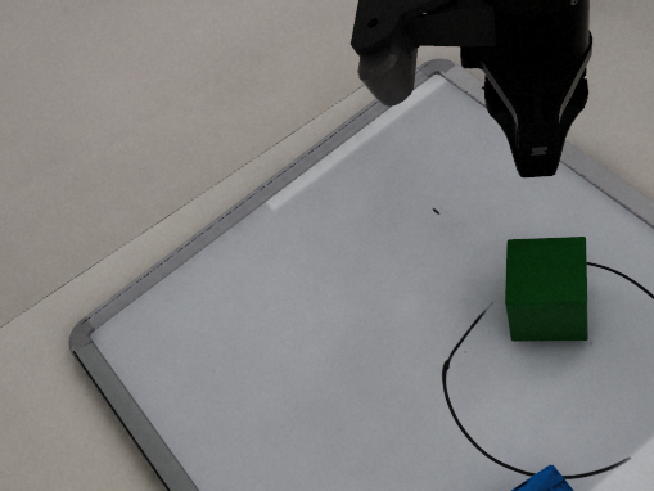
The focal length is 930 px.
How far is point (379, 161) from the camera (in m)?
0.71
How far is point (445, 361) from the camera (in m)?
0.61
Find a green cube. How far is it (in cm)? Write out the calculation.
Position in the image: (547, 273)
Edge pixels: (545, 237), (547, 340)
Size in the image = sqrt((547 - 545)^2 + (340 - 237)^2) = 103 px
Actual size ≈ 6.5 cm
Depth = focal length * actual size / size in the image = 930 * 6.5 / 103 = 58.7 cm
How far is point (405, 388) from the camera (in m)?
0.60
